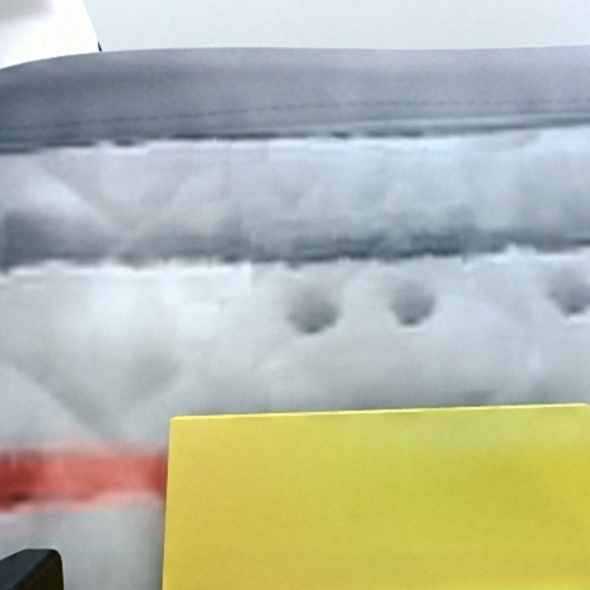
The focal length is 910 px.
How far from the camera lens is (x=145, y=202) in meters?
0.181

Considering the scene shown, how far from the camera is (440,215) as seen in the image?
0.582 ft

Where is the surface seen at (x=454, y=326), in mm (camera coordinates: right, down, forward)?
(29, 6, 165)

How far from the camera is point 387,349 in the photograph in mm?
164

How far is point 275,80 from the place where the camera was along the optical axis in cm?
19.5

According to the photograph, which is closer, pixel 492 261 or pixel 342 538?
pixel 342 538

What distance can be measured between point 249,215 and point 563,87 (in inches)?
2.88

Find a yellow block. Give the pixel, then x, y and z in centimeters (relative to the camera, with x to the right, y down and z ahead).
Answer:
[267, 567], at (-0.3, 3.5, 11.6)

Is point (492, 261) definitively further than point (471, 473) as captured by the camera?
Yes

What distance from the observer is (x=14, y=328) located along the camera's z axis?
168mm

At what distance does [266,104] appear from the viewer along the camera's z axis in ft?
0.630

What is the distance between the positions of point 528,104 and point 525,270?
0.041 meters

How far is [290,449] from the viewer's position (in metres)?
0.124

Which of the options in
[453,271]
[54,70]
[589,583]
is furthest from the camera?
[54,70]

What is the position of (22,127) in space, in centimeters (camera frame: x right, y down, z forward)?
(-5.6, -3.4, 19.1)

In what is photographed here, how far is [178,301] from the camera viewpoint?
170 millimetres

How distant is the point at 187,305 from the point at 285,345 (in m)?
0.020

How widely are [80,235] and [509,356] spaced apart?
0.275 ft
